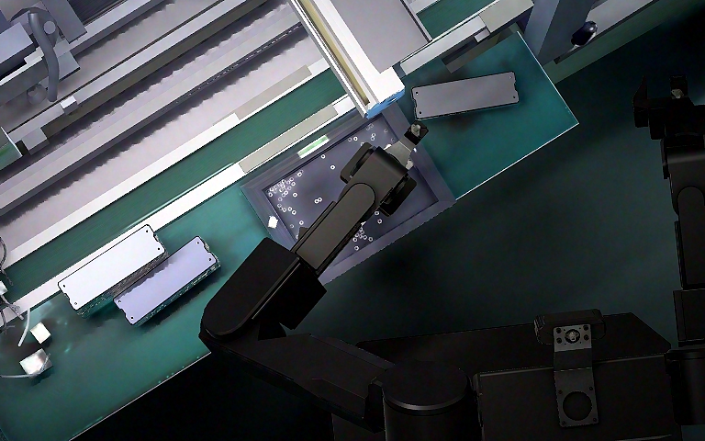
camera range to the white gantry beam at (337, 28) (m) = 4.1
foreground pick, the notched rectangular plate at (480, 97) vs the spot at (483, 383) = spot at (483, 383)
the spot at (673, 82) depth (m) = 4.2
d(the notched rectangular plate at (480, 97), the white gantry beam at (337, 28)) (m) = 0.4
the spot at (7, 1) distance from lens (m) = 4.5
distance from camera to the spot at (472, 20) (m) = 4.4
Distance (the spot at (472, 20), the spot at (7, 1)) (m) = 0.8
